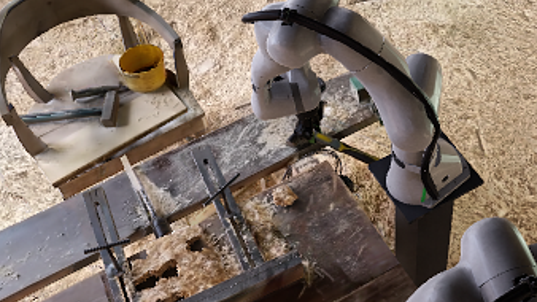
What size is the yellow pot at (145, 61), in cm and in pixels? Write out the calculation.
Real size ≈ 17.6 cm
Edges: (139, 44), (146, 93)
Size in the image = √((146 - 139)² + (93 - 44)²) = 49 px
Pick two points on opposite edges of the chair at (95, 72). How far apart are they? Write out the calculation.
Real size ≈ 57.9 cm
Edges: (1, 116), (177, 35)
Size in the image = √((177 - 1)² + (116 - 35)²) = 194 px
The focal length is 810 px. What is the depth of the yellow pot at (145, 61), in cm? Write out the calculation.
Distance = focal length · real size / size in the image = 810 · 17.6 / 49 = 290.9 cm
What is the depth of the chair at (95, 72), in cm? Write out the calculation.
Distance = focal length · real size / size in the image = 810 · 57.9 / 194 = 241.7 cm
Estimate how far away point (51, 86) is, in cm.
281.0
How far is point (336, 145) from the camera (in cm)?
236.2
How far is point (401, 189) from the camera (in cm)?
208.1
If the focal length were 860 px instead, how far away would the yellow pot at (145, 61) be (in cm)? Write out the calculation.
Distance = focal length · real size / size in the image = 860 · 17.6 / 49 = 308.9 cm
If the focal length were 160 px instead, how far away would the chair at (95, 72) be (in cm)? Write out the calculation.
Distance = focal length · real size / size in the image = 160 · 57.9 / 194 = 47.8 cm
